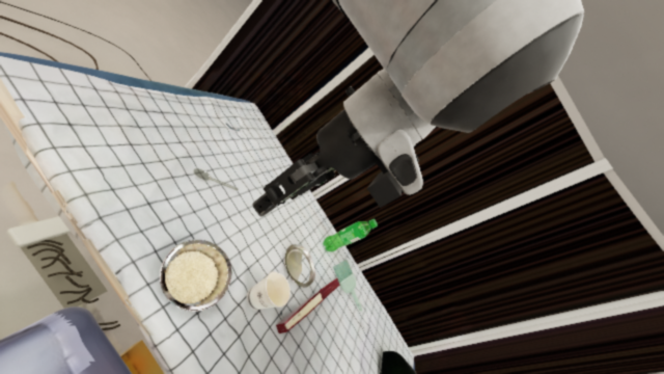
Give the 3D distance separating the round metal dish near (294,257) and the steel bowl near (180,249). Best guess: 35 cm.
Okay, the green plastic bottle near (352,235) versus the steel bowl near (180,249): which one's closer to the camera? Going with the steel bowl.
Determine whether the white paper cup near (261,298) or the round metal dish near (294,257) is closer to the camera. The closer one is the white paper cup.
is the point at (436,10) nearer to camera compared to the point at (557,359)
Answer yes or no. Yes
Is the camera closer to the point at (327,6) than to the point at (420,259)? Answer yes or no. Yes
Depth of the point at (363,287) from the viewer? 97 cm or so.
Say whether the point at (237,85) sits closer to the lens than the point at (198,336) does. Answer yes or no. No
